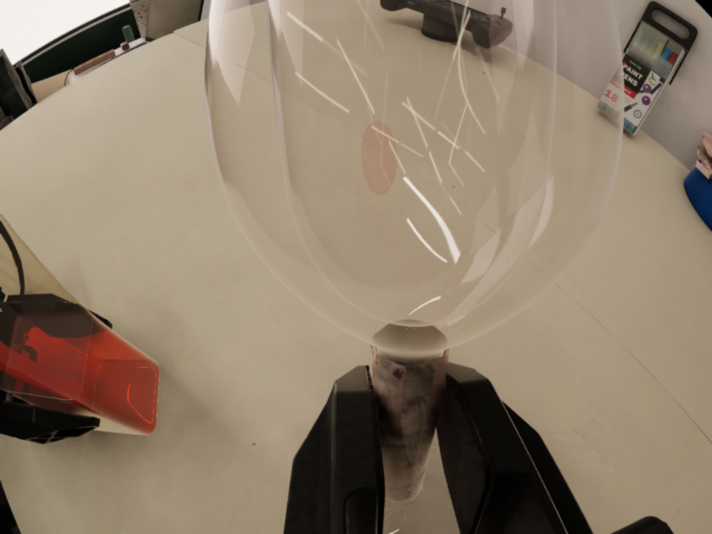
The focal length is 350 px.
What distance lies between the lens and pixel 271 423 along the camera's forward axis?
16.8 cm

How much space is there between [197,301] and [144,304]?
39mm

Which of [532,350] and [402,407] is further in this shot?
[532,350]

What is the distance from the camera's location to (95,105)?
346 millimetres

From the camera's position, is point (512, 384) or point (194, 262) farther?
point (194, 262)

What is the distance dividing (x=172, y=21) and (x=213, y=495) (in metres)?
1.149

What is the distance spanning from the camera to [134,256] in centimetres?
22.0

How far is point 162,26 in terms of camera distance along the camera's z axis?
2.636 feet

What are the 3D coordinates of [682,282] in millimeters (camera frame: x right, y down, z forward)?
(303, 15, 228)

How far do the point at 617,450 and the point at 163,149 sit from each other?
1.420 feet

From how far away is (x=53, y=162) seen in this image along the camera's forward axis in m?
0.283

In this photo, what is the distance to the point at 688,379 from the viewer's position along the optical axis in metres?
0.178

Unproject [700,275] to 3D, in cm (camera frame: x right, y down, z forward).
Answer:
(34.6, 0.9, 23.3)

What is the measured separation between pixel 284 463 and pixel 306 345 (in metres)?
0.067

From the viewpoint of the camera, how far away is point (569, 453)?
0.159 meters

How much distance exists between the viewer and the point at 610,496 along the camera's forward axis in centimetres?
14.1

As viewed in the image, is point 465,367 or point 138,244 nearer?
point 465,367
